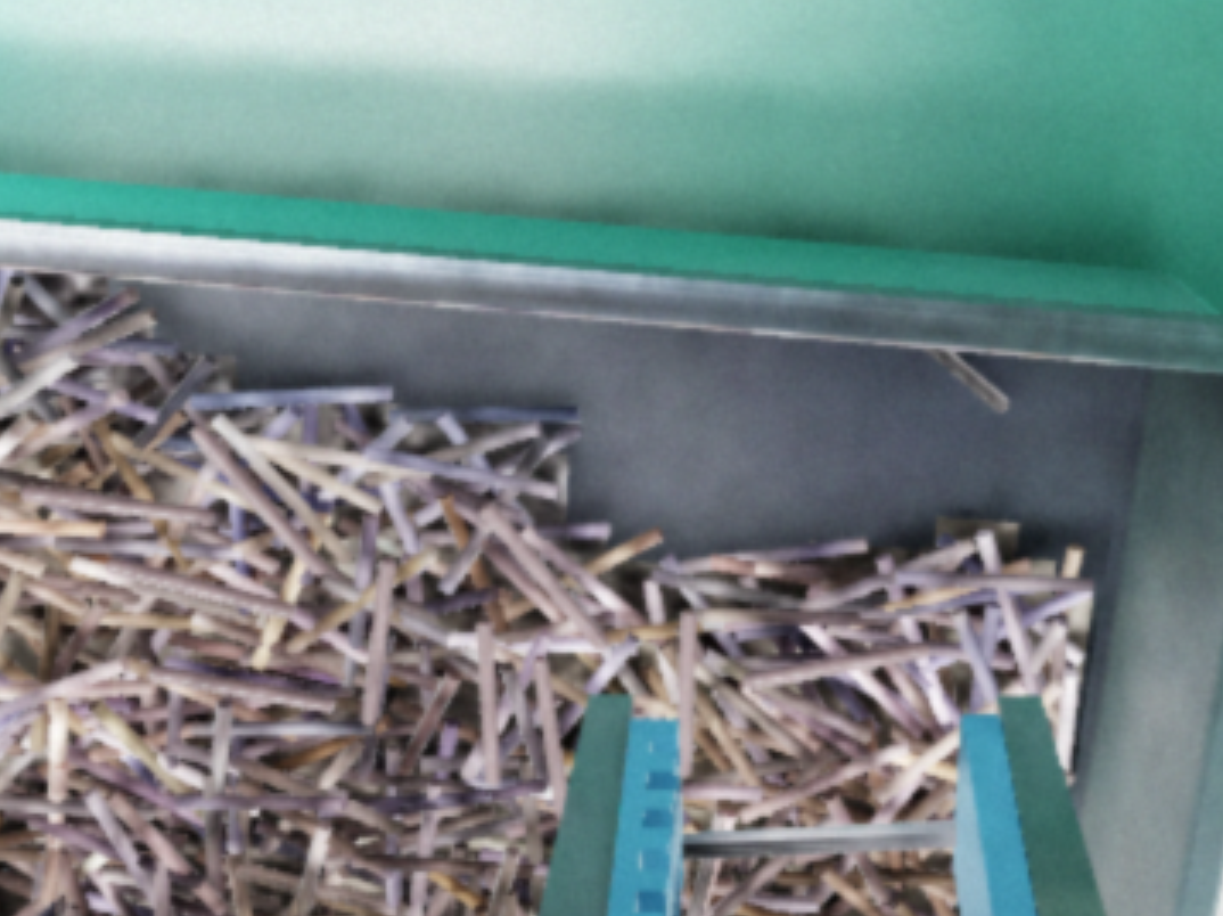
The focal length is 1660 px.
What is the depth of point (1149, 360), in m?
0.17
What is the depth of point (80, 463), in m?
0.22
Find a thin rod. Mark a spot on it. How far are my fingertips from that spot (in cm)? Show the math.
Where the fingertips would meet: pixel (813, 784), depth ≈ 13.6 cm
Thin rod: pixel (859, 839), depth ≈ 13.6 cm
Ahead = object depth − fingertip depth = 13.6 − 13.6 = 0.0 cm
Right of the fingertips ≈ 0.4 cm
Down from the fingertips ≈ 0.4 cm
Total distance = √(ahead² + right² + down²) = √(0.0² + 0.4² + 0.4²) = 0.6 cm
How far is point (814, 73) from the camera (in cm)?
20.6
